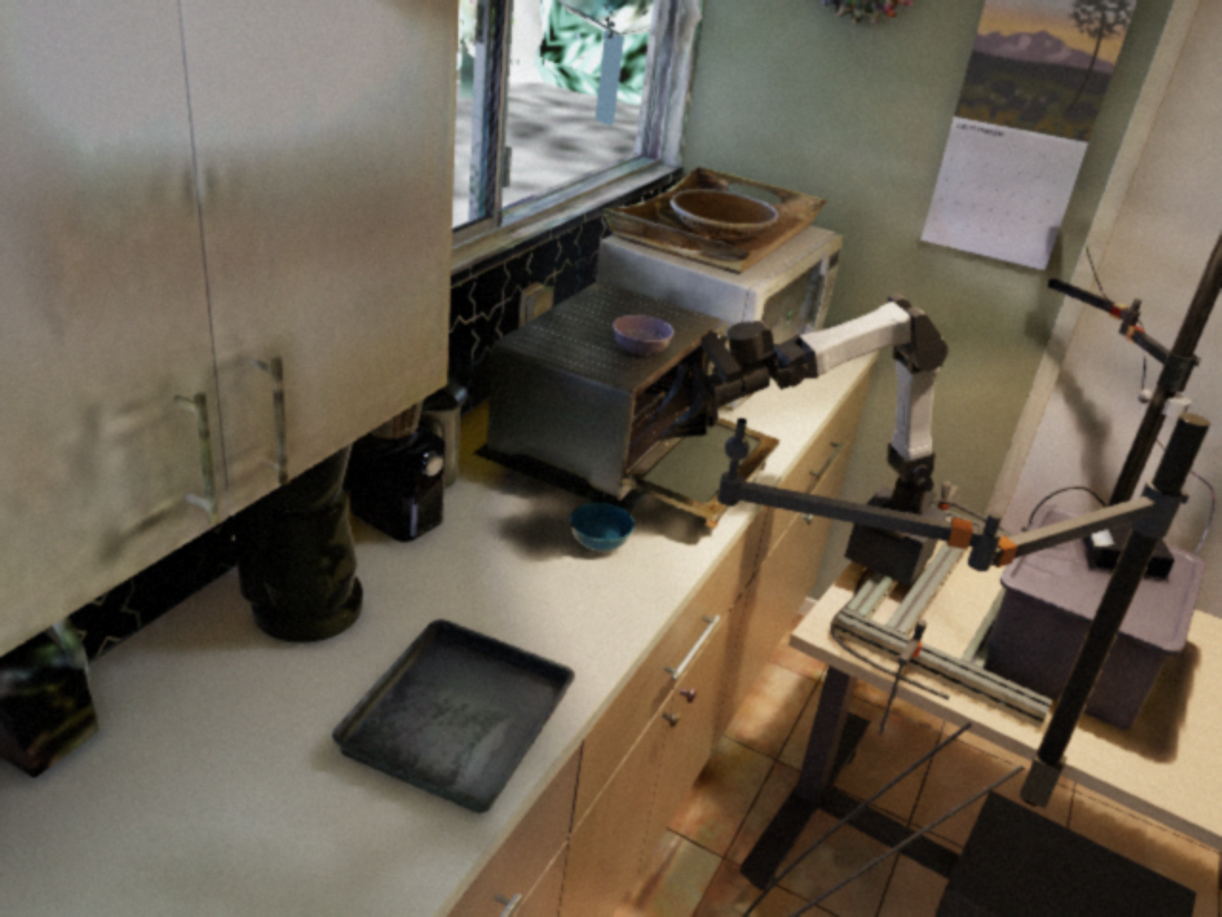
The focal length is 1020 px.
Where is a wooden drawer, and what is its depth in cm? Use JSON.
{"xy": [732, 579], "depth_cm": 204.4}
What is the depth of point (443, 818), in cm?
130.2
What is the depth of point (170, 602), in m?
1.564
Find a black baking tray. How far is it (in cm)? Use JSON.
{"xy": [472, 736], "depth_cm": 141.9}
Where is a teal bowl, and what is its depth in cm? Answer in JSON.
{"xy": [613, 520], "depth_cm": 188.1}
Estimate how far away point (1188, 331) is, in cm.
193.1
